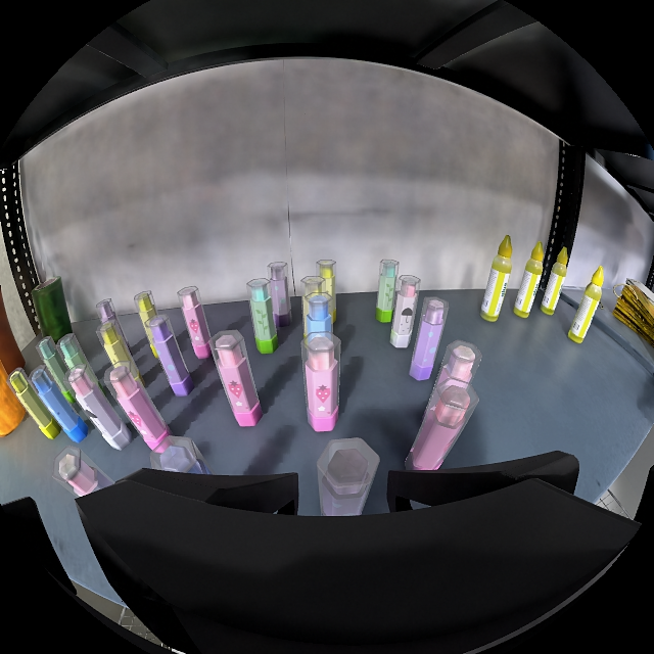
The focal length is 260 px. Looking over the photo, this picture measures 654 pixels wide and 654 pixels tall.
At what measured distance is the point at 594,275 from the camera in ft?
0.70

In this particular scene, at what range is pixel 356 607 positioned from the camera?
12 mm

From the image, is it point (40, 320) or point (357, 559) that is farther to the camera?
point (40, 320)

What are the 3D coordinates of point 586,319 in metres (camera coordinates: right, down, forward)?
(0.377, -0.011, 0.236)

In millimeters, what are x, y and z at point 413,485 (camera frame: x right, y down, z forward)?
(27, 49, 66)

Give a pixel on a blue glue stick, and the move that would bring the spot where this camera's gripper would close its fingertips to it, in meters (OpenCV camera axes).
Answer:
[61,411], offset (-0.228, 0.002, 0.028)

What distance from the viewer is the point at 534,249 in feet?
0.91

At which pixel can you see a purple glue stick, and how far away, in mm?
(436,308), 184 mm

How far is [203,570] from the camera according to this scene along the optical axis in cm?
1.5

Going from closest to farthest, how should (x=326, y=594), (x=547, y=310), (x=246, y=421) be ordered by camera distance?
(x=326, y=594) < (x=246, y=421) < (x=547, y=310)

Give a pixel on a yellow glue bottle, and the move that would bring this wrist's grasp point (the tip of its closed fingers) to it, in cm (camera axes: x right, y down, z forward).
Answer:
(526, 281), offset (29.3, -13.6, 20.4)

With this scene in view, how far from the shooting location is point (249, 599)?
0.044 ft

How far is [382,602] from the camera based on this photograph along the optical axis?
0.041ft

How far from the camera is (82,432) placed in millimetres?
140

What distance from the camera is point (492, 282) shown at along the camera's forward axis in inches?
11.46

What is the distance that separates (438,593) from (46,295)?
0.49m

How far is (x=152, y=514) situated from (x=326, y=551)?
2.2cm

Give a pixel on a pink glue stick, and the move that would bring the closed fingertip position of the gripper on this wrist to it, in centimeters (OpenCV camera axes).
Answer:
(234, 353), offset (-6.2, -5.2, 5.1)

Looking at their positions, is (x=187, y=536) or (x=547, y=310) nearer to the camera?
(x=187, y=536)

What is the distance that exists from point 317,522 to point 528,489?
30 mm
